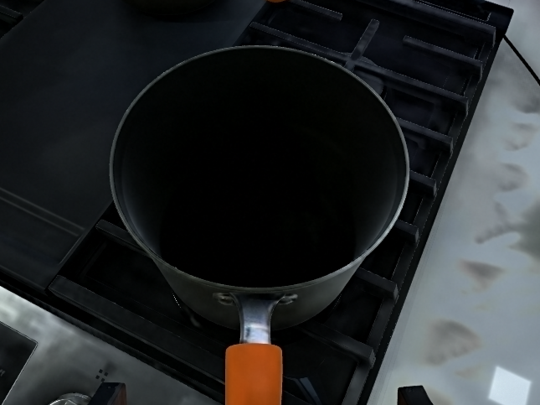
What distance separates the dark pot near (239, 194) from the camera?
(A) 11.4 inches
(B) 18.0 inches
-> (B)
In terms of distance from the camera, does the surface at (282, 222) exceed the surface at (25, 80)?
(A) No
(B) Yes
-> (A)
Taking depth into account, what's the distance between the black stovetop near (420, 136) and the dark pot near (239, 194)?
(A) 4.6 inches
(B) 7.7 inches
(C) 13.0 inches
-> (B)
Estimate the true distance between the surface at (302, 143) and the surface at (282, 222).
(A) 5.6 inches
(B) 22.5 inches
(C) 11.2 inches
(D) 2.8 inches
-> (D)
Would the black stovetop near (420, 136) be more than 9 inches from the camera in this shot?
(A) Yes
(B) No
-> (A)
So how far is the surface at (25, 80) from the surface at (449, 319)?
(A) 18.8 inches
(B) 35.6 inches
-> (A)
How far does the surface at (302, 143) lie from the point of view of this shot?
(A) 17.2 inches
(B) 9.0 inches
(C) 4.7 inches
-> (A)
